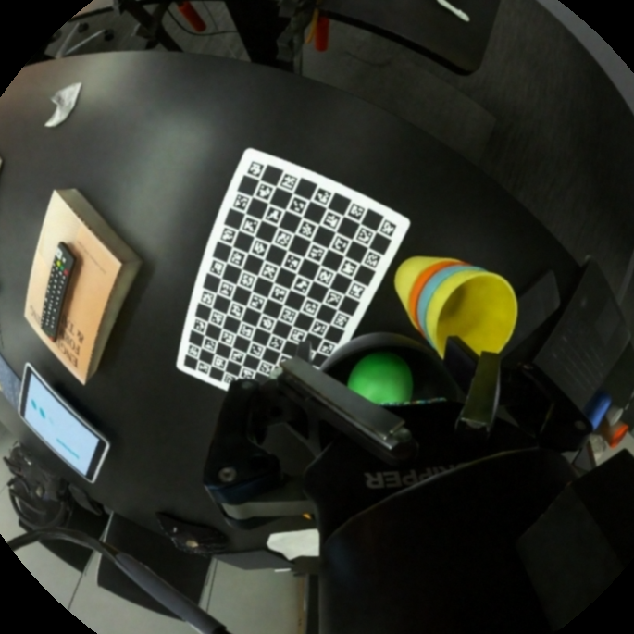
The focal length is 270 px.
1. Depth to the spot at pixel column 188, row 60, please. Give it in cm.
20.2
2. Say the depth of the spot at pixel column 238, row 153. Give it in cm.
25.5
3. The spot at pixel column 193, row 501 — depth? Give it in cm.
48.9
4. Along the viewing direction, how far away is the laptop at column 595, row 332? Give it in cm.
31.7
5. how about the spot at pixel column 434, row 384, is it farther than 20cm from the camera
Yes.
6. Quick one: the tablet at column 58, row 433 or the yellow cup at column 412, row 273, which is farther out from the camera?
tablet
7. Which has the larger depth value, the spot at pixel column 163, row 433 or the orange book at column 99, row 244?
spot at pixel column 163, row 433
